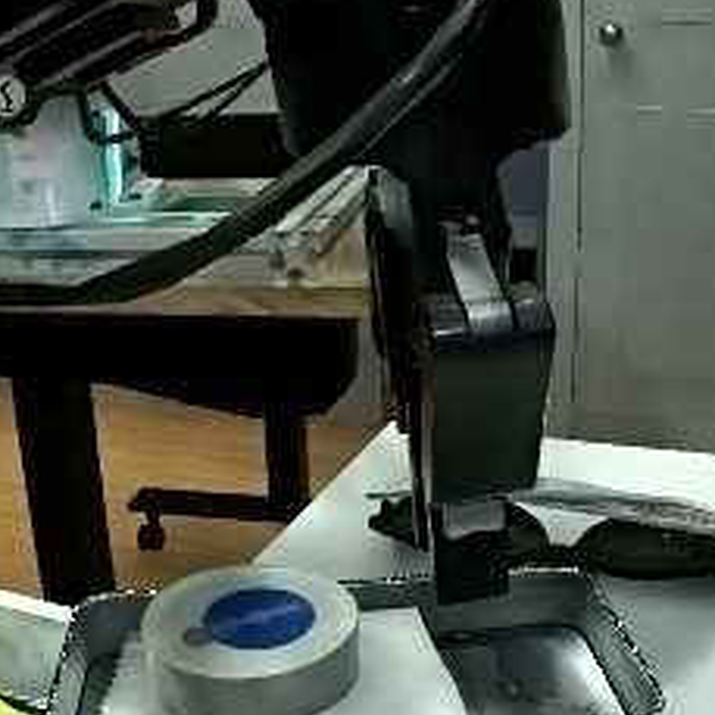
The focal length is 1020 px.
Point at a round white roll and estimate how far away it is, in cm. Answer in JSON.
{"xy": [273, 635], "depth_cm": 24.3}
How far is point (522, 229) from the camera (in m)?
0.929
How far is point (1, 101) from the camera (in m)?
0.787
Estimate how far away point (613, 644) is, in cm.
27.0
